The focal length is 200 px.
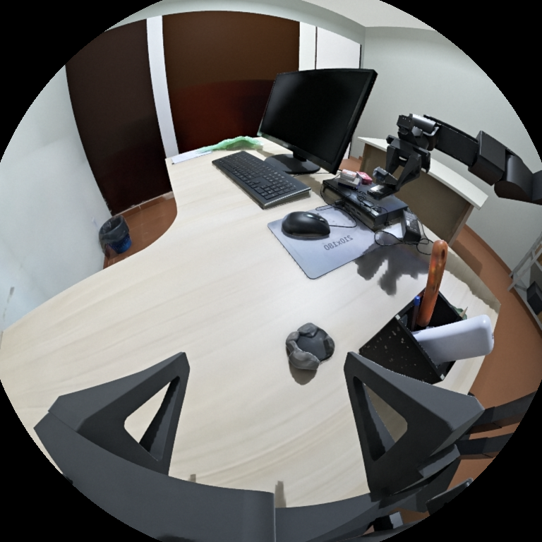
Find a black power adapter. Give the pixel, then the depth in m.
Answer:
(409, 230), 0.392 m

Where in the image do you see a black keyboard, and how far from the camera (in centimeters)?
[250, 175], 57.8 centimeters

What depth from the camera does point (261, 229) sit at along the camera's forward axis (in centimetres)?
42.5

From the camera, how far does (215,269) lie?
351 millimetres

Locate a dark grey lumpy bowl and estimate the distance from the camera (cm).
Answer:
(314,341), 26.2 cm

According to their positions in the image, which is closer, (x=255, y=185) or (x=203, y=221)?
(x=203, y=221)

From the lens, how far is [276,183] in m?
0.533

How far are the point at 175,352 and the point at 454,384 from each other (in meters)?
0.447

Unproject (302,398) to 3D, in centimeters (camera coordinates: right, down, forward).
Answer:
(3.9, 15.9, 21.5)

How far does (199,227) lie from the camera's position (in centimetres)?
43.3

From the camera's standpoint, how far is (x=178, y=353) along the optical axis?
95mm

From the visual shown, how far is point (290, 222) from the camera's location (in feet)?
1.296

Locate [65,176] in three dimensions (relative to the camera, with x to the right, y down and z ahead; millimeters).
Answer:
(-1493, -691, 791)

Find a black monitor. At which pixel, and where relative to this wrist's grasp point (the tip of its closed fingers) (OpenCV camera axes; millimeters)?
(303, 97), offset (114, -637, 394)

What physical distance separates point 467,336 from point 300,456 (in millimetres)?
222

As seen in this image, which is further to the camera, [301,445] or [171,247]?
[171,247]

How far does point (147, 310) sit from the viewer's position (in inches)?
11.52

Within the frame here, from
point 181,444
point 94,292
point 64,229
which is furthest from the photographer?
point 64,229

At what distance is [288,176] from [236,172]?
177 millimetres

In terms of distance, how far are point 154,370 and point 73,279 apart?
1.314 meters

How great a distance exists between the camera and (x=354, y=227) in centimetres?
42.8
